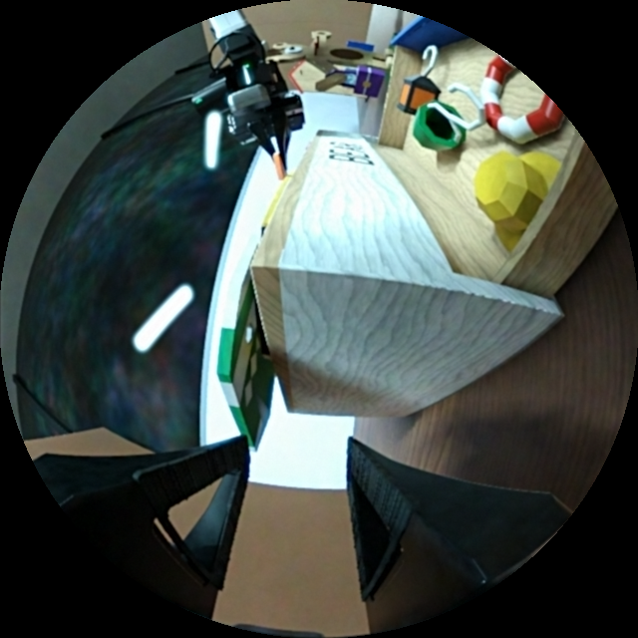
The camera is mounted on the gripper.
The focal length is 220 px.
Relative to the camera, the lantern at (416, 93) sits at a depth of 0.121 meters.
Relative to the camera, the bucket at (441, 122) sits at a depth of 0.117 meters.
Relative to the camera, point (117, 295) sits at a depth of 0.555 meters.
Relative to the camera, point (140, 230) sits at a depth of 0.604 meters.
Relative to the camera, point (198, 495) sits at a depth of 0.307 meters.
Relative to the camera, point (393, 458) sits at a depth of 0.235 meters.
